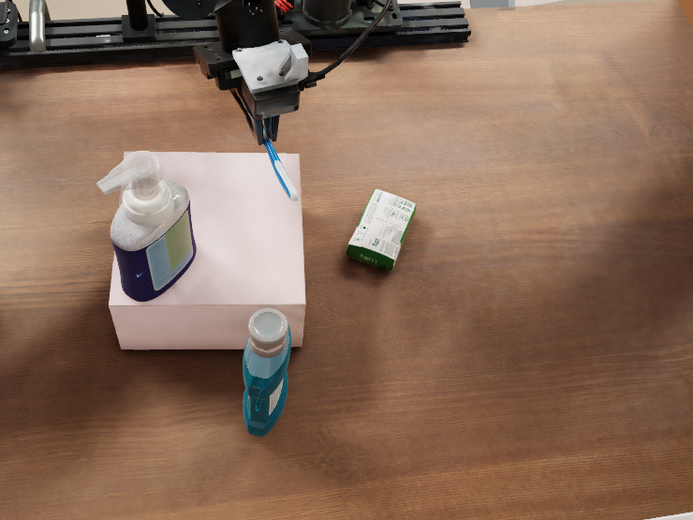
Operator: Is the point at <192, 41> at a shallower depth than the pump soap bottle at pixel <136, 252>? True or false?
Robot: False.
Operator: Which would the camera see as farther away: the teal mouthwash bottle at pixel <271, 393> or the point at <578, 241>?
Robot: The point at <578, 241>.
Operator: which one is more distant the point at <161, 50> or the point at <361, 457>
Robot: The point at <161, 50>.
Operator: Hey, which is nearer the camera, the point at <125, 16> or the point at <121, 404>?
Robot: The point at <121, 404>.
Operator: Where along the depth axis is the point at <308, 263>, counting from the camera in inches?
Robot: 37.6 inches.
